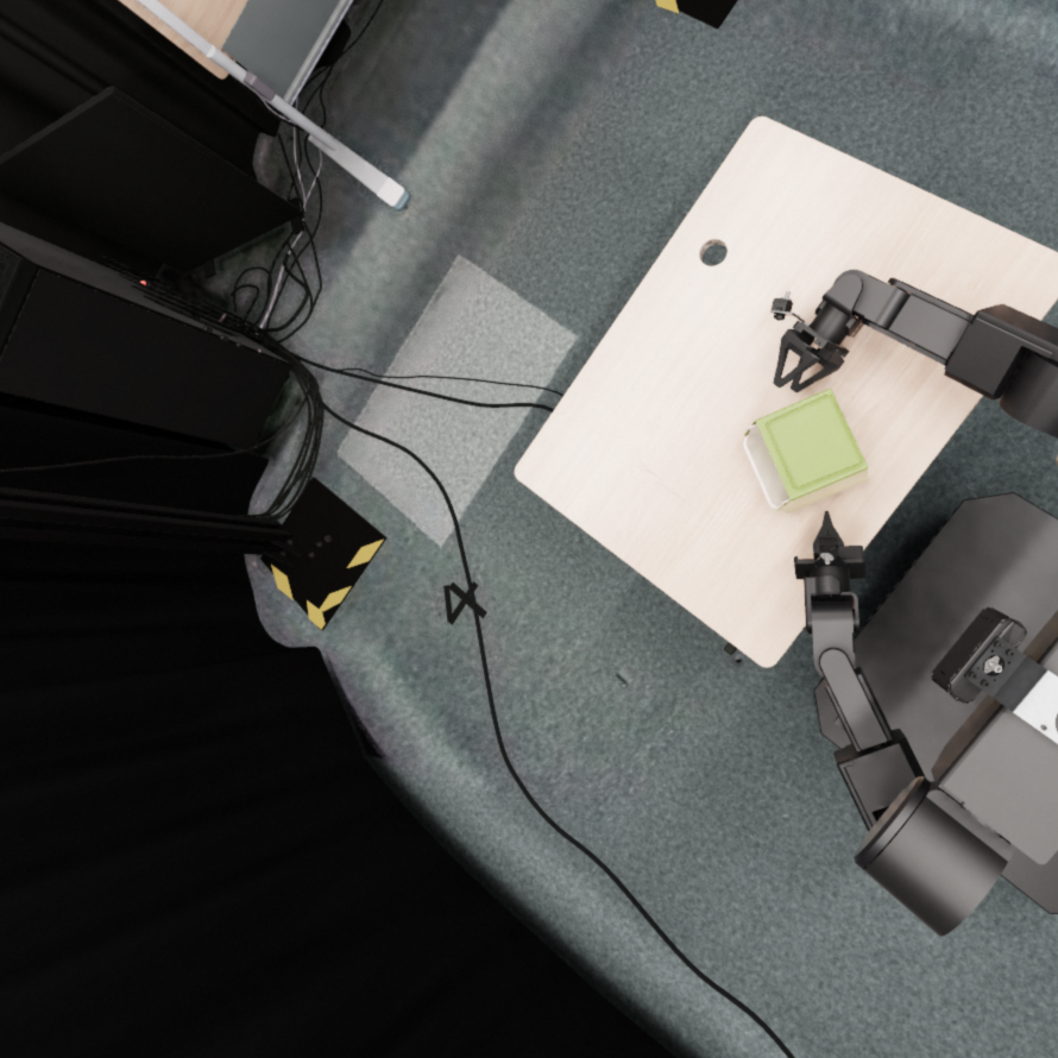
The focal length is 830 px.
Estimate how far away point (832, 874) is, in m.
1.875
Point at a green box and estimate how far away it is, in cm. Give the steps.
Position in the image: (798, 447)
Opposite edges: (756, 474), (852, 432)
Span in pixels = sqrt((852 - 756)^2 + (474 - 432)^2) = 105 px
Actual span: about 16.9 cm
Depth = focal length * actual span / span in pixels = 830 * 16.9 / 105 = 133.6 cm
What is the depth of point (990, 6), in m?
1.936
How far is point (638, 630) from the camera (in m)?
2.109
